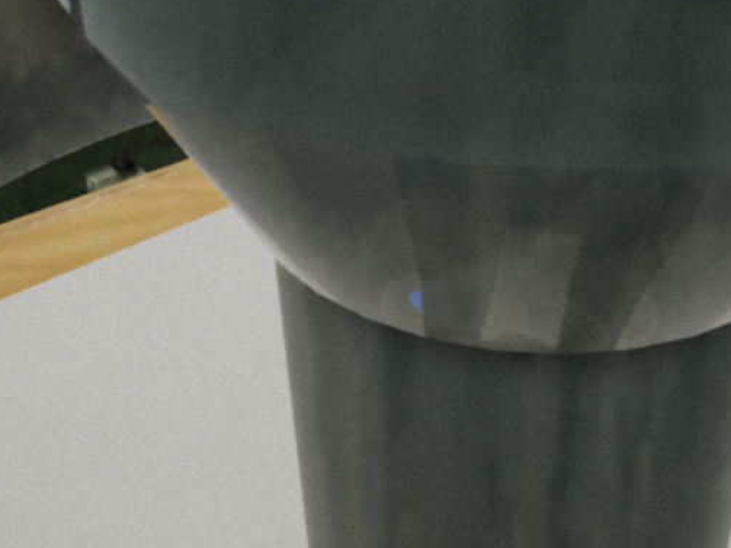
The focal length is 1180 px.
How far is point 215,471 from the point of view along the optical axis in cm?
26.5

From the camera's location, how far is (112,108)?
92 mm

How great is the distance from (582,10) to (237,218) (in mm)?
327

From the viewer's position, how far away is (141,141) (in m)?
1.662

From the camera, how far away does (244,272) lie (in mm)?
331

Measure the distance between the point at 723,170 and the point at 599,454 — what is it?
2.0 cm

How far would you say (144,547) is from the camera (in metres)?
0.247

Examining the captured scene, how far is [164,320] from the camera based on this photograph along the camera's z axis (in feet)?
1.026

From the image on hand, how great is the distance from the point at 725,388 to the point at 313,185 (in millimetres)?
23

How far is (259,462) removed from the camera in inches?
10.51

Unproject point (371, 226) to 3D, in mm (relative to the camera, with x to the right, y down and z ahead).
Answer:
(0, -2, 38)

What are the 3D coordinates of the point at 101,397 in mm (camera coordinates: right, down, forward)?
(-63, 29, 287)

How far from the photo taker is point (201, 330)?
0.309 metres

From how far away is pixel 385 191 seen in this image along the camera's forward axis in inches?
1.41

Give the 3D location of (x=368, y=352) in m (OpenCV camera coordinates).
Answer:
(0.000, 0.003, 0.050)
